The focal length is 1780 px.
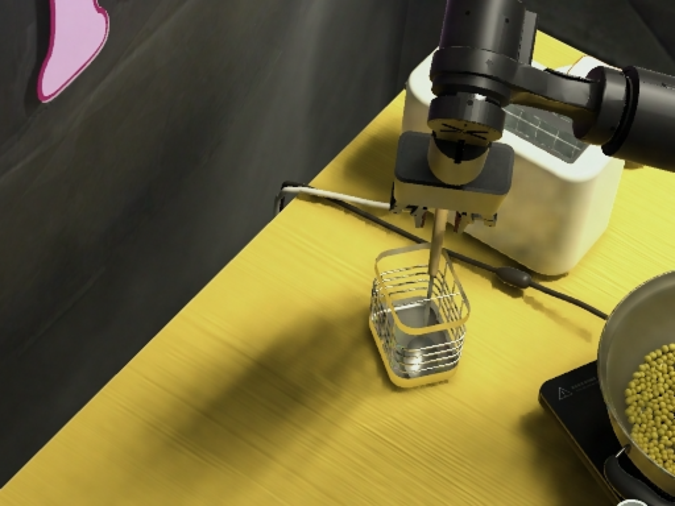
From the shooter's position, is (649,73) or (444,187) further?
(444,187)

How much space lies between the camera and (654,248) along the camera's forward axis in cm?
187.3

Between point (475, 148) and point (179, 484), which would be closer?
point (475, 148)

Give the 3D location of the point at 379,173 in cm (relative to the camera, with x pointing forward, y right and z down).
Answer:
(191.8, 4.5, -8.6)

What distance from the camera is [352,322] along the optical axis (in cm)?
178.3

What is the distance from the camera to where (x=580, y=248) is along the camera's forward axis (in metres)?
1.817

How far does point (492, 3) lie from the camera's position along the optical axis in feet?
4.299

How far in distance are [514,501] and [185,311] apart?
38.2 cm

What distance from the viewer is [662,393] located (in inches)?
66.16

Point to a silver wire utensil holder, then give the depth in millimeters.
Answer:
(392,331), 1695 millimeters

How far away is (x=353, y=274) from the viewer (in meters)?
1.823

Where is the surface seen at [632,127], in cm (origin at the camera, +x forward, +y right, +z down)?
(132.4, 22.0, -9.4)

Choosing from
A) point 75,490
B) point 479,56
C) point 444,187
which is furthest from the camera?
point 75,490

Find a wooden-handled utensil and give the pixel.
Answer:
(438,227)

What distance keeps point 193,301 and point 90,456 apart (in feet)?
0.687

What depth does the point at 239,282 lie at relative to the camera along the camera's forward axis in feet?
5.928

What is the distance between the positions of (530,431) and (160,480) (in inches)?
14.10

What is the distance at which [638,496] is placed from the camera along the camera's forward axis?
1.520m

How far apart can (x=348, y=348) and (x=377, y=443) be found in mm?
115

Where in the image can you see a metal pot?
(632, 323)

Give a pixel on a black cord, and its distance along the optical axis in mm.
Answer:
[514,274], 1806 mm
